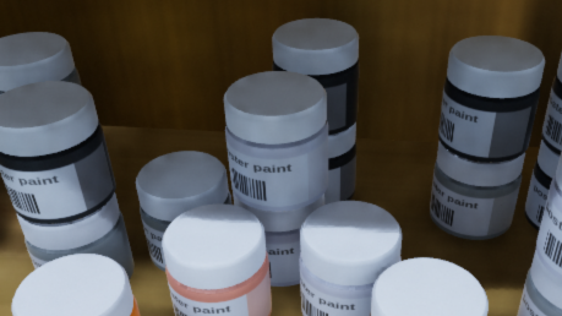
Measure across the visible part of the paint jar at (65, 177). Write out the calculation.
Real size ≈ 4.6 cm
Endpoints: (10, 195), (111, 163)
Apparent size = √((111 - 10)² + (195 - 163)²) = 106 px
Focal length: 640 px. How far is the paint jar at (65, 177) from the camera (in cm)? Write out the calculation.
Depth = focal length × real size / apparent size = 640 × 4.6 / 106 = 27.8 cm
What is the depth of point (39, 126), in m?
0.267
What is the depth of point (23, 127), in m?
0.266
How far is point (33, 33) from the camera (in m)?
0.347
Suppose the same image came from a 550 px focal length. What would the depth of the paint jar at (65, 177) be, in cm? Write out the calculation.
Depth = focal length × real size / apparent size = 550 × 4.6 / 106 = 23.9 cm
